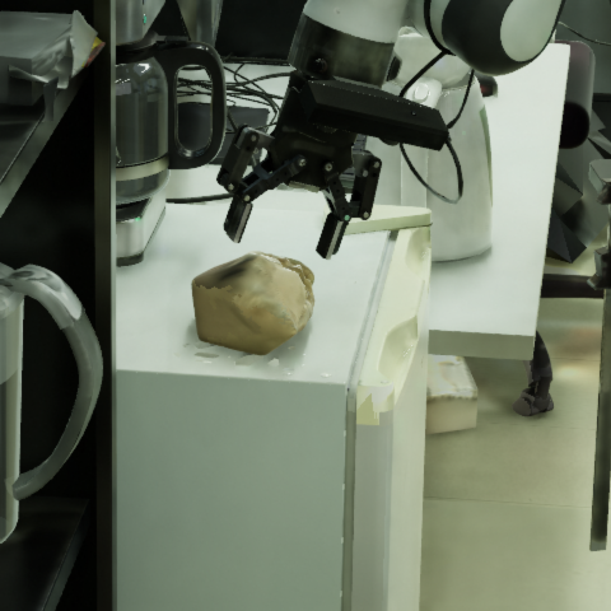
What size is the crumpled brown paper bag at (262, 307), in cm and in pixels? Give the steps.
Physical span ≈ 11.6 cm
Opposite edges: (194, 312), (314, 304)
Span in the image = √((314 − 194)² + (312 − 304)²) = 120 px
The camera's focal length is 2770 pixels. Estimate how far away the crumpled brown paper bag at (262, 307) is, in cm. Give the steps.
Depth = focal length × physical span / span in the image = 2770 × 11.6 / 120 = 267.8 cm
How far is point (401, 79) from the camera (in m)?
3.16
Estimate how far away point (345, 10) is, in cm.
241.2
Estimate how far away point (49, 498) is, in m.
2.52
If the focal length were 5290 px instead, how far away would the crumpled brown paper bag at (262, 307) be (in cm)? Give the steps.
Depth = focal length × physical span / span in the image = 5290 × 11.6 / 120 = 511.4 cm
